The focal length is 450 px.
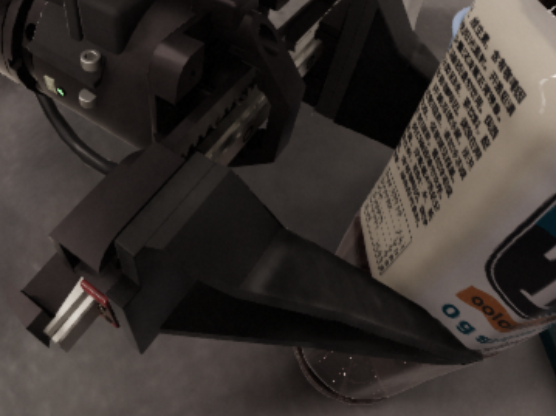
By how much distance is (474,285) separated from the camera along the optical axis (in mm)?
84

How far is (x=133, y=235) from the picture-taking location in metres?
0.072

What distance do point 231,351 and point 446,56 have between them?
0.527 feet

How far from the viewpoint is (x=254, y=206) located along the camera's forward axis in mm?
88

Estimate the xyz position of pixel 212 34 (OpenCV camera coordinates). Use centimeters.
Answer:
(-1.6, -4.5, 11.0)

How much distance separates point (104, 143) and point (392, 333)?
0.211 metres

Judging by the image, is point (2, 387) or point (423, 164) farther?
point (2, 387)

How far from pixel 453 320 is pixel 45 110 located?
17.8cm

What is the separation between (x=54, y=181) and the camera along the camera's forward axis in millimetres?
230

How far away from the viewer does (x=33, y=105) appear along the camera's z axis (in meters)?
0.259

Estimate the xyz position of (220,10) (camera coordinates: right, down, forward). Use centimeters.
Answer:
(-1.2, -4.8, 10.1)

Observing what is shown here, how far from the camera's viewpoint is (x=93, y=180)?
0.769ft

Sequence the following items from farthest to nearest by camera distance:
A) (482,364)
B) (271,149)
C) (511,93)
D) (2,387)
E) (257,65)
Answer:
(482,364) → (2,387) → (271,149) → (257,65) → (511,93)

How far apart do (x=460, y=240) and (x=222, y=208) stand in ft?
0.147

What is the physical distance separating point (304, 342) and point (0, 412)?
150mm

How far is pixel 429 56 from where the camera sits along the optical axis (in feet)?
0.459

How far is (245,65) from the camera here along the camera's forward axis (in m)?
0.117

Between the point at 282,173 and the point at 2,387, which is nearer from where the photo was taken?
the point at 2,387

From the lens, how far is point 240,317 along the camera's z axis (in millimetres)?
117

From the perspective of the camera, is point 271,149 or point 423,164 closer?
point 423,164

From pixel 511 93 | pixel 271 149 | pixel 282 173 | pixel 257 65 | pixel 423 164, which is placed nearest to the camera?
pixel 511 93

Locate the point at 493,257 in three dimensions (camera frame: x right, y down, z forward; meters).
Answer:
(0.040, 0.009, 0.076)

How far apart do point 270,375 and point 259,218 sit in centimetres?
12.7
